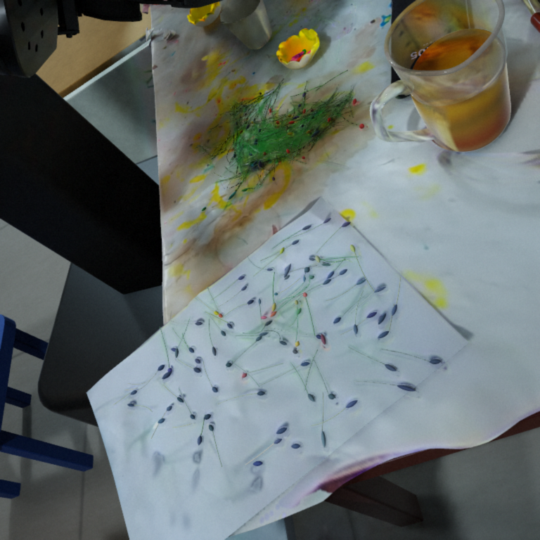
(1) Estimate the true distance between the yellow bowl seen at (311, 42) and the white sheet seen at (261, 304). In centimeters, please.
Solution: 33.5 cm
(2) In this image, is the spot at (438, 521) over 100 cm away from the camera?
Solution: no
(3) Which is farther out, the white sheet seen at (261, 304) or the yellow bowl seen at (311, 42)?
Solution: the yellow bowl
(4) Who is nearer to the camera, the spot at (358, 519) or the white cup seen at (252, 15)?
Solution: the white cup seen at (252, 15)
(5) Report the depth value at the spot at (38, 131). In centimeters, please.
Solution: 73.8 cm
